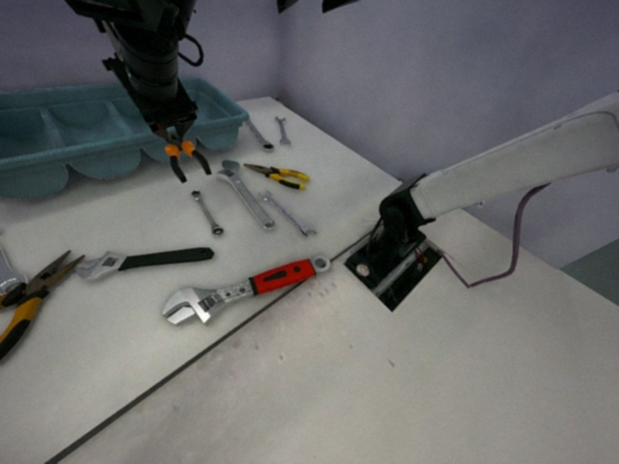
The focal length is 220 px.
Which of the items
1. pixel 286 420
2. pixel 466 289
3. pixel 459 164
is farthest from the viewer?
pixel 466 289

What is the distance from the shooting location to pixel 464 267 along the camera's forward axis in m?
0.444

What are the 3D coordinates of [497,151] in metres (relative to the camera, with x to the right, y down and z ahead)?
(0.209, -0.090, 0.242)

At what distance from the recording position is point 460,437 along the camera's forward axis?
26.8 cm

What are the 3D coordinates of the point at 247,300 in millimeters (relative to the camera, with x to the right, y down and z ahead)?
(-98, 109, 342)

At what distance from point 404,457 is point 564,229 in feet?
1.717

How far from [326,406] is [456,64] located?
667 mm

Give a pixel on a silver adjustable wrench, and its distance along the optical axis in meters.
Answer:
(233, 168), 0.525 meters

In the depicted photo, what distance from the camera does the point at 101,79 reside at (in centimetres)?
56.5

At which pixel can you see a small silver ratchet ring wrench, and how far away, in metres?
(216, 229), 0.414 metres

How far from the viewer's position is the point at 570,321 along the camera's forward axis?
0.397 m

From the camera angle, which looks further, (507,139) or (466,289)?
(507,139)

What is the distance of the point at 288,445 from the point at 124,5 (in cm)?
45.2

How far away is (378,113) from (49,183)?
0.760 metres

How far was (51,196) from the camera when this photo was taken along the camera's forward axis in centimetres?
41.6

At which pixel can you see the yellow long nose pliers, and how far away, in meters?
[32, 298], 0.290 meters

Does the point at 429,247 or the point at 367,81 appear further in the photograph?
the point at 367,81

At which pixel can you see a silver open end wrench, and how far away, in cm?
(299,224), 45.1 cm

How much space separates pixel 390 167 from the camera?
2.211 feet

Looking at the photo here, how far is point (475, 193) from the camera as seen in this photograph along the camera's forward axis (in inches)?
10.48

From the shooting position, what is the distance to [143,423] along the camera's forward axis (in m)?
0.237
